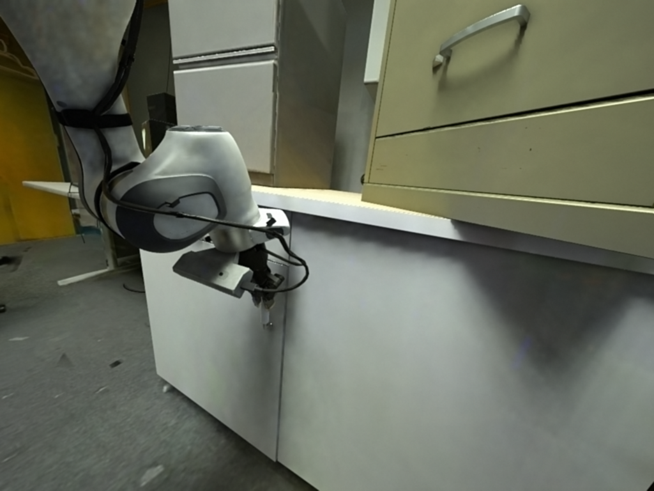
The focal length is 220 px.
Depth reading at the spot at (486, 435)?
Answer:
Roughly 377 millimeters from the viewpoint.
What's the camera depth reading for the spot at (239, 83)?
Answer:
It's roughly 603 millimeters from the lens.
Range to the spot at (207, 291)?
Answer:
I'd say 622 millimeters.
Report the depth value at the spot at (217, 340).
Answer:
Depth: 651 millimeters.
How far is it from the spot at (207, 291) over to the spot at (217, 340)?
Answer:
The distance is about 155 millimeters.
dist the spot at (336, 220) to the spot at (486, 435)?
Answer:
Roughly 456 millimeters.
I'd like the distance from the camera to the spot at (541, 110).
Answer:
Looks like 227 millimeters.
